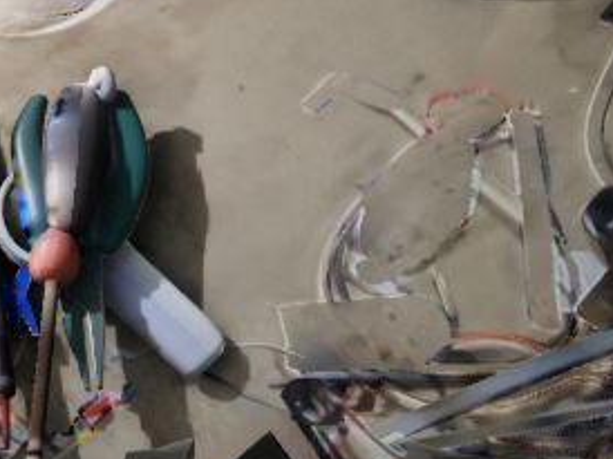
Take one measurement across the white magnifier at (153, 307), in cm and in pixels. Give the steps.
Real size ≈ 7.3 cm
Edges: (102, 259), (212, 363)
Size in pixels = √((212 − 102)² + (363 − 259)²) = 151 px
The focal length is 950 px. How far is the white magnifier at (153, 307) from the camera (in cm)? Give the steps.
Depth = focal length × real size / size in pixels = 950 × 7.3 / 151 = 45.9 cm
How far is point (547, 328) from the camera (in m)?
0.48
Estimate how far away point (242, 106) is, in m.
0.52
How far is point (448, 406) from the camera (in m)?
0.45
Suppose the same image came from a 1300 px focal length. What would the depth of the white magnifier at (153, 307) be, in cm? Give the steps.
Depth = focal length × real size / size in pixels = 1300 × 7.3 / 151 = 62.8 cm
